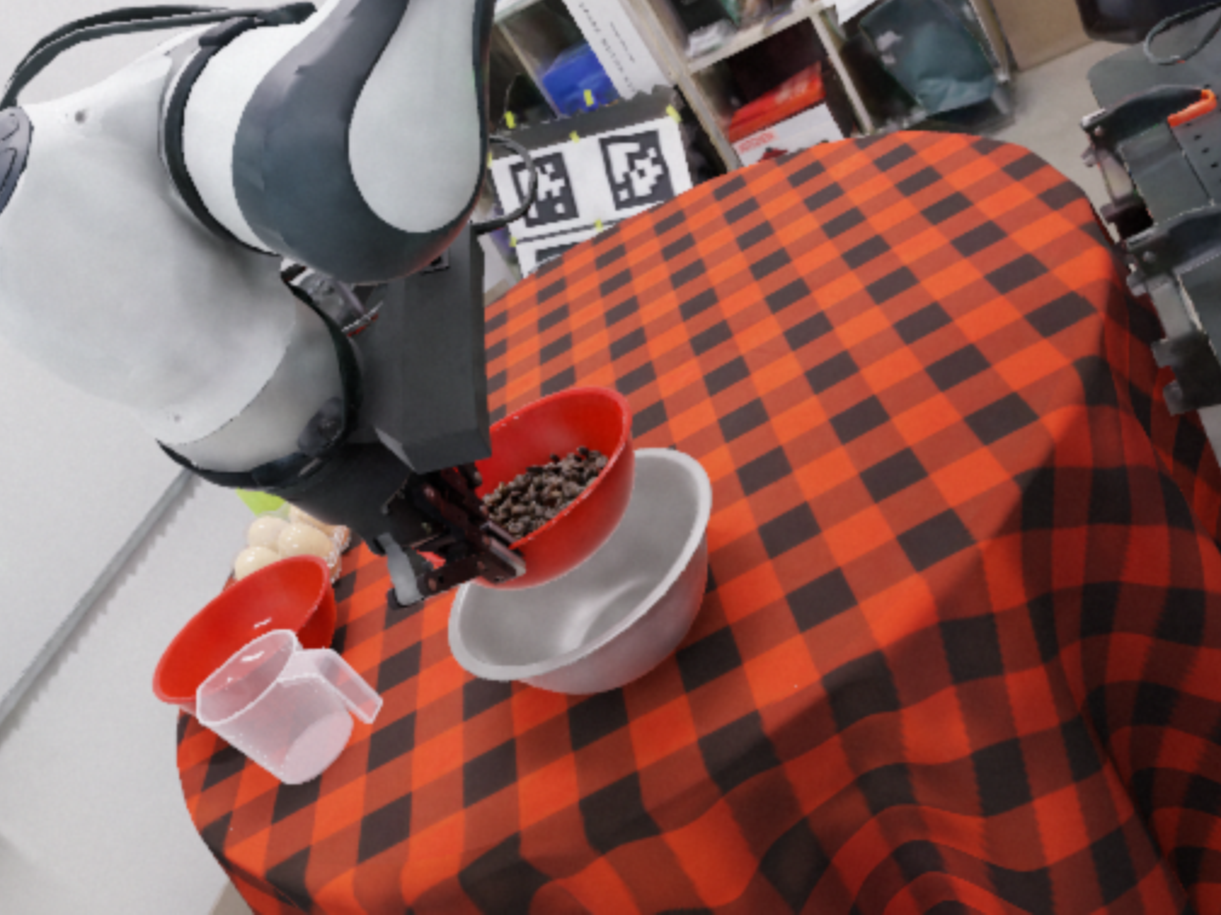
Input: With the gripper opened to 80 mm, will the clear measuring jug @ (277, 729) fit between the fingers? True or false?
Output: False.
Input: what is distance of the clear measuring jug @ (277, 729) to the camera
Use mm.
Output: 841 mm.
